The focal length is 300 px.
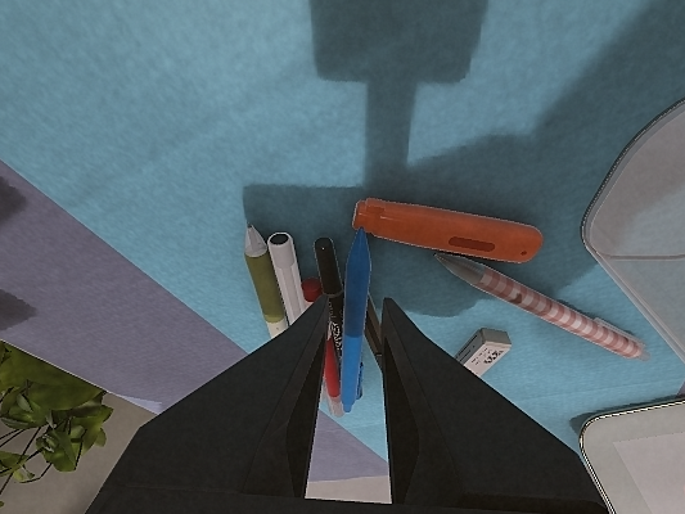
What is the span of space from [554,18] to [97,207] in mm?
170

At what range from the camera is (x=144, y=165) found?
0.112 m

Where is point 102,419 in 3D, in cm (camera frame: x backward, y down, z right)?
(-42.4, 23.4, -34.3)

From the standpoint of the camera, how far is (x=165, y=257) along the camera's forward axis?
14.3 cm

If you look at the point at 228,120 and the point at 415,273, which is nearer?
the point at 228,120

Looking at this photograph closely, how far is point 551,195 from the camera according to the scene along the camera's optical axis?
110mm

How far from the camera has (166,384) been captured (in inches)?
9.36

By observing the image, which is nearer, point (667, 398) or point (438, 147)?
point (438, 147)

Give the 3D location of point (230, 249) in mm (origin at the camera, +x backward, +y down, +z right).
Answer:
(-137, -3, -51)

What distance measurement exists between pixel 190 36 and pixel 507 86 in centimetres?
9.2

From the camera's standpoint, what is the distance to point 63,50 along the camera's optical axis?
90 mm

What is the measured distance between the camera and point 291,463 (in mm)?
83

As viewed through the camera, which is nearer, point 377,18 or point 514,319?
point 377,18

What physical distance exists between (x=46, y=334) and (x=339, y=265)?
0.207m

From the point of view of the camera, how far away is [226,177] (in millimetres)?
113

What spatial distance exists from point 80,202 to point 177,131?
6.0cm

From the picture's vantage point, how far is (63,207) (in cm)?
12.7
